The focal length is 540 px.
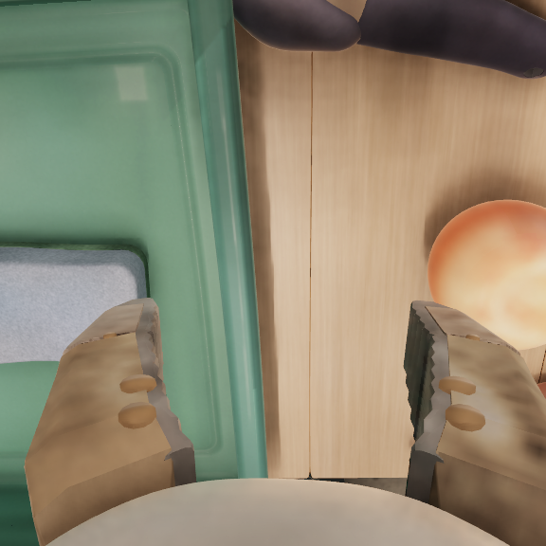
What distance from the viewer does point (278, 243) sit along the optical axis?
0.307m

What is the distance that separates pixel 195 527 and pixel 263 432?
22.0cm

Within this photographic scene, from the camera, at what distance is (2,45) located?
0.850ft

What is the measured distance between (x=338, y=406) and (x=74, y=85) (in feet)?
0.810

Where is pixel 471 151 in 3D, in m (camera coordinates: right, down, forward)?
(0.104, -0.064, 0.283)

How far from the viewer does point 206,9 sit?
0.189 meters

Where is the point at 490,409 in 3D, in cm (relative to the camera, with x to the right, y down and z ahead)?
(4.0, 2.5, 9.9)

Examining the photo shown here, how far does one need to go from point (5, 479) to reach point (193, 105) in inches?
11.67

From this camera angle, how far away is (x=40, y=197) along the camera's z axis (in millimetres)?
292

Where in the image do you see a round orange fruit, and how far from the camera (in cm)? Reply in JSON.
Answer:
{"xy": [536, 255], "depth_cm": 24.0}

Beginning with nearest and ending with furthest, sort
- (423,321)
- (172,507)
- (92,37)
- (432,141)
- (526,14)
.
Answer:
(172,507), (423,321), (526,14), (92,37), (432,141)

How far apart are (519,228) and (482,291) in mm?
33

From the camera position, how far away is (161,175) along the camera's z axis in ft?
0.937

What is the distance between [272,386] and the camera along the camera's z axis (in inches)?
13.80

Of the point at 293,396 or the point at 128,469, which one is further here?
the point at 293,396

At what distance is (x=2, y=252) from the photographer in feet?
0.951

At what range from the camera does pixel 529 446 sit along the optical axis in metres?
0.091

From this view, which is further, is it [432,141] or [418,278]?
[418,278]
